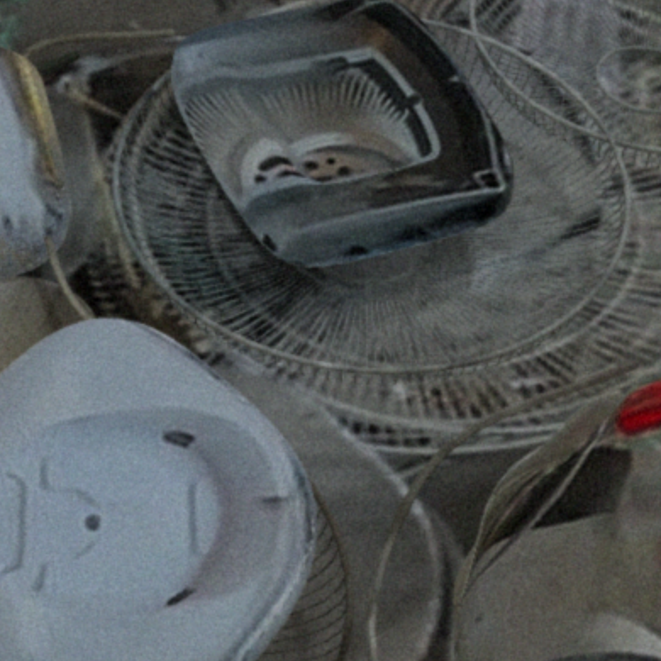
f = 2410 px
Which of the surface at (202, 655) and the surface at (272, 77) is the camera farther from?
Answer: the surface at (272, 77)
Which one is closer to the lens, the surface at (46, 658) or the white rounded motor cover at (0, 105), in this image?
Answer: the surface at (46, 658)
What's the depth of the surface at (422, 41) in this frame (feet)?
Answer: 5.4 feet
How far apart are the white rounded motor cover at (0, 105) and the surface at (272, 77) in real space, point to point (feet)?
Answer: 0.6 feet
In this image, which is closer: the surface at (107, 394) or the surface at (355, 44)?
Answer: the surface at (107, 394)
Say how far the surface at (107, 394) is from the surface at (46, 658). Use feet.
Answer: 0.6 feet
What depth does the camera see the surface at (133, 333) at (feet)?
Answer: 4.7 feet
